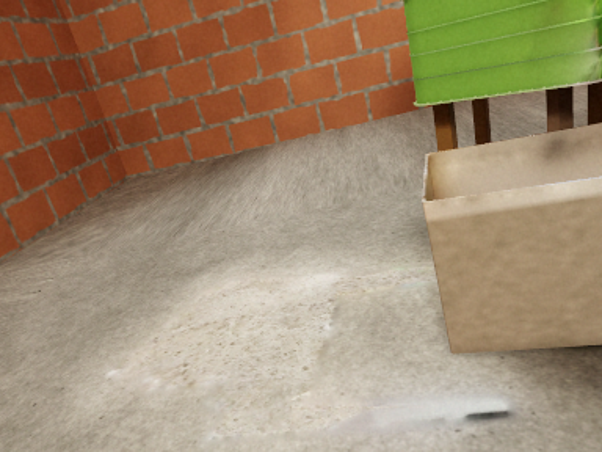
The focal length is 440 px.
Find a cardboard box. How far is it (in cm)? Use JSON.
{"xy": [514, 277], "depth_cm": 65.4}
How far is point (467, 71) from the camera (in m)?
0.84
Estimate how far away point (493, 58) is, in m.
0.81
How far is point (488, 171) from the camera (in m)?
0.82
